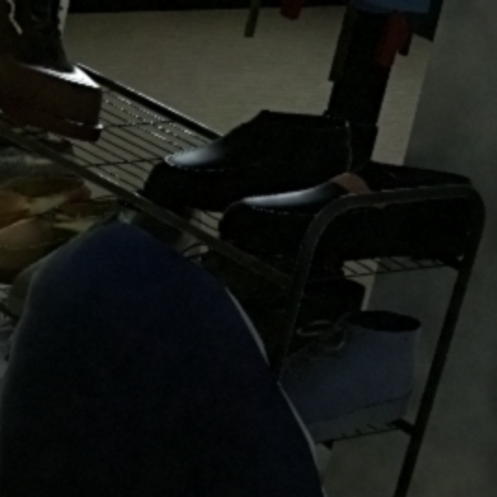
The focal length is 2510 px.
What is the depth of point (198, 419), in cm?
253.0
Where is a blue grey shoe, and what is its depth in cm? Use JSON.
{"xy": [380, 382], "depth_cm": 287.7}
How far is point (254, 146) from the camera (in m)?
2.878
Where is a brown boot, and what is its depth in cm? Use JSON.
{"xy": [43, 82], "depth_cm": 296.6}
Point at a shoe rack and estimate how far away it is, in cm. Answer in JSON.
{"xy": [477, 200], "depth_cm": 279.3}
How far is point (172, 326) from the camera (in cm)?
255.1
